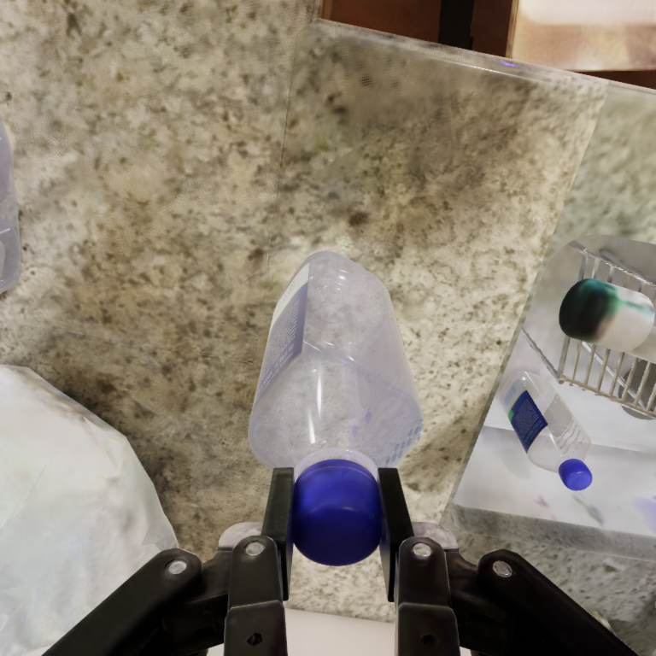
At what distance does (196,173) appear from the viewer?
1.171 feet

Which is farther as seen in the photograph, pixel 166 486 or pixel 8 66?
pixel 166 486

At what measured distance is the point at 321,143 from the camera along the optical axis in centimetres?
34.5

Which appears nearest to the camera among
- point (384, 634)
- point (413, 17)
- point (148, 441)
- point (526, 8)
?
point (526, 8)

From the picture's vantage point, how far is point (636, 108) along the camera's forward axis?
33.1 cm

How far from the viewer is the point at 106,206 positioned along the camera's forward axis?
36.9cm

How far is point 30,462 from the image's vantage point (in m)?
0.37

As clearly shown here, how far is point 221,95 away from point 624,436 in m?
0.71

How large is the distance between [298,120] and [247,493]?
1.159 feet

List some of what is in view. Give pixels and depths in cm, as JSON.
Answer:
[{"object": "bottle", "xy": [313, 350], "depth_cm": 18.4}, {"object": "green white cylinder", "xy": [591, 305], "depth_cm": 38.2}, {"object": "wire rack", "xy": [553, 372], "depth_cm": 48.0}]

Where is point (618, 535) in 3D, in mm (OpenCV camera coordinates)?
(328, 233, 548)

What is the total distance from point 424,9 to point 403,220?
0.90m

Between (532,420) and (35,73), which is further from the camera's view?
(532,420)

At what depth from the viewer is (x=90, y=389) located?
0.44m

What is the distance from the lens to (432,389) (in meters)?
0.43

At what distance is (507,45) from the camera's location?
406mm

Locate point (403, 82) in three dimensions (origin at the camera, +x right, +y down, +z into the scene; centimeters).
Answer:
(5.1, -16.5, 32.7)

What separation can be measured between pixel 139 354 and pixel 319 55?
277 millimetres
